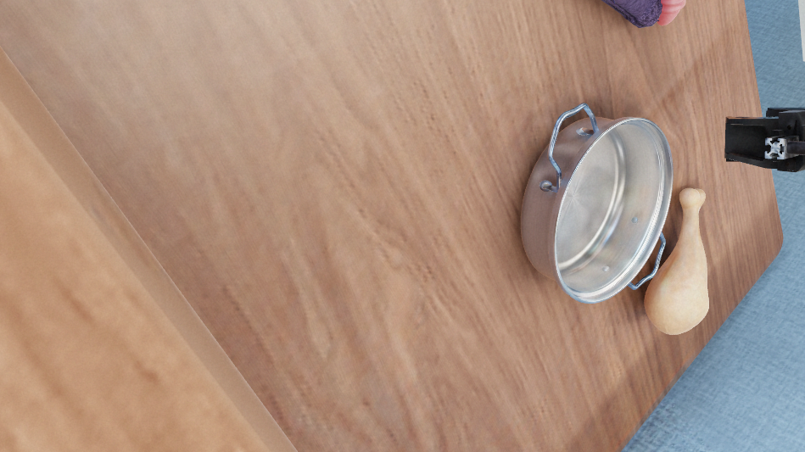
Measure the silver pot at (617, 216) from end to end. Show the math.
Real size ≈ 9.5 cm
Opposite edges: (574, 299), (620, 118)
Size in pixels = sqrt((620 - 574)^2 + (299 - 118)^2) = 187 px
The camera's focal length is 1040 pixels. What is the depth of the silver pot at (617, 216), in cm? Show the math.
Distance from the camera = focal length * real size / size in pixels = 1040 * 9.5 / 187 = 52.8 cm
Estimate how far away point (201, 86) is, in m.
0.36
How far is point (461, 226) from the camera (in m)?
0.49
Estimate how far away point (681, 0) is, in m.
0.52
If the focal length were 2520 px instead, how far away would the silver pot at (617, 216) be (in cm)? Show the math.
Distance from the camera = focal length * real size / size in pixels = 2520 * 9.5 / 187 = 128.0 cm
